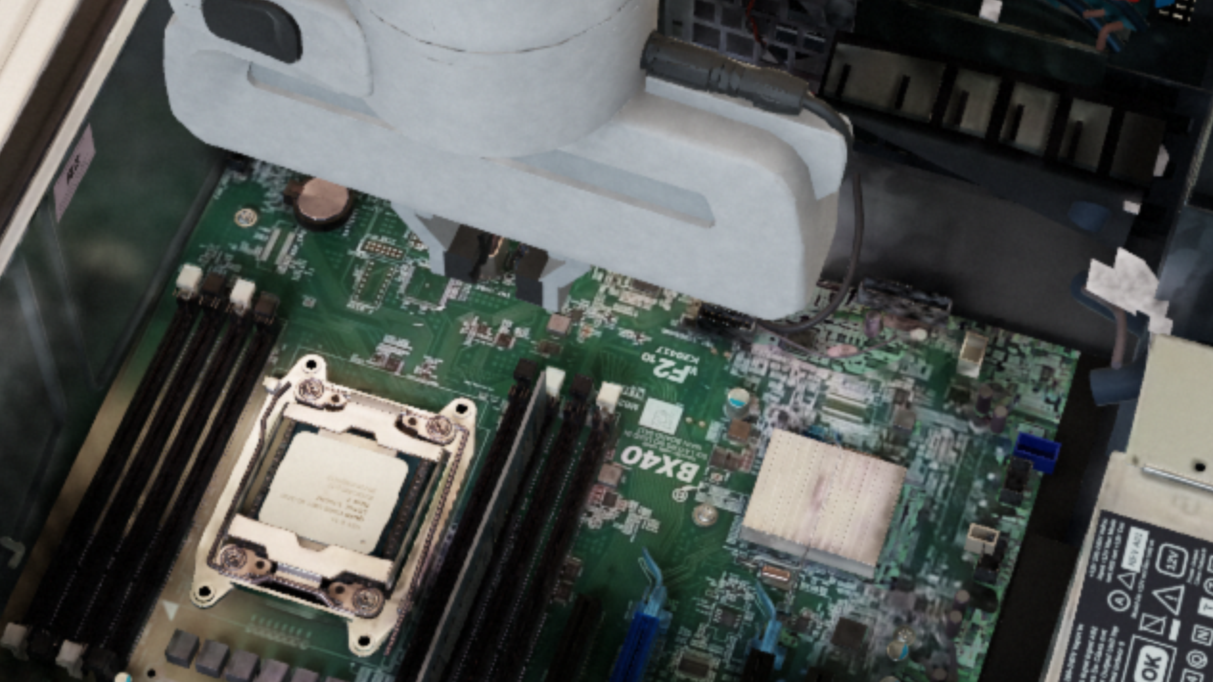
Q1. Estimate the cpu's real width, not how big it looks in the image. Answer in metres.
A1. Just about 0.044 m.

